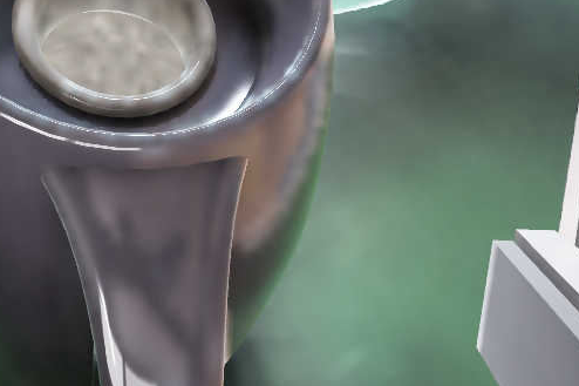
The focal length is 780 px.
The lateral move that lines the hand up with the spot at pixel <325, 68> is 16mm right.
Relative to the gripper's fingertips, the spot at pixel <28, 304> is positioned 46mm left, 36mm down and 77mm forward.
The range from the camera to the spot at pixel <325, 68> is 152mm.
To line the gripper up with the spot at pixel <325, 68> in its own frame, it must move 11mm up.
